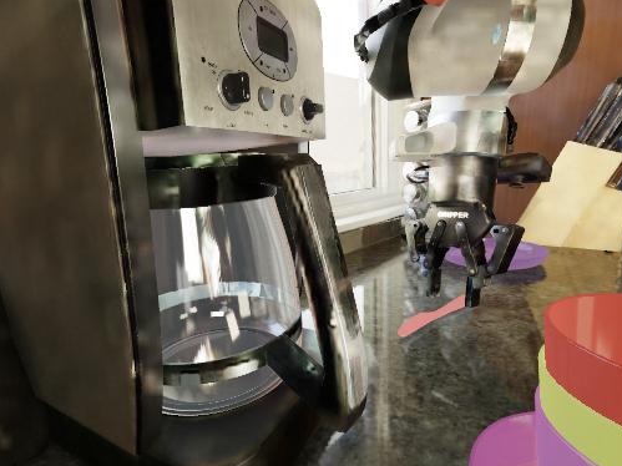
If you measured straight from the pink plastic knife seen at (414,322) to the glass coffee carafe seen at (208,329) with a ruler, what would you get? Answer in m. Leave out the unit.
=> 0.297
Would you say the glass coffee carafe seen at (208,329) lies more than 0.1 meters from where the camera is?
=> yes
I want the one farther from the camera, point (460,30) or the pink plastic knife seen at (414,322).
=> pink plastic knife seen at (414,322)
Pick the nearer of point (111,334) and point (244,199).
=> point (111,334)
